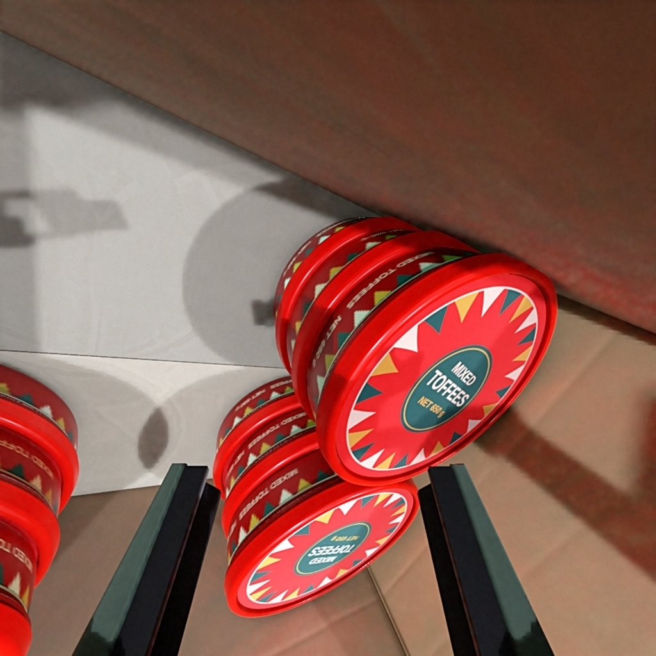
Operator: Quick check: point (188, 149) or point (73, 373), which is closer to the claw?
Robot: point (188, 149)
Operator: What's the distance to point (165, 298) from the camera position? Report lengths in mm. Just the number.
Robot: 302
